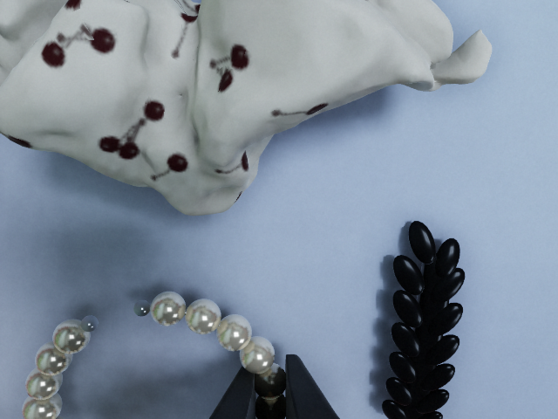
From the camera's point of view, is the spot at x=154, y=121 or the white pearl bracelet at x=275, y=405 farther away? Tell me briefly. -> That would be the white pearl bracelet at x=275, y=405.
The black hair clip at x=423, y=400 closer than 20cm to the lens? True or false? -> true
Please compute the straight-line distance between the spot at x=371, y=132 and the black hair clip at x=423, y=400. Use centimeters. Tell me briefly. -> About 7.5cm.
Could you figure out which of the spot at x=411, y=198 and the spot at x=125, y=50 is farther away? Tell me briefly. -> The spot at x=411, y=198 is more distant.
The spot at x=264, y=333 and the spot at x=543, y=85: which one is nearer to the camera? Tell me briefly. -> the spot at x=543, y=85
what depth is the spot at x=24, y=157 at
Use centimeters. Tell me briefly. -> Close to 9.8cm.
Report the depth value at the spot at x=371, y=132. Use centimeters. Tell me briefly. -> It's roughly 9.7cm from the lens.
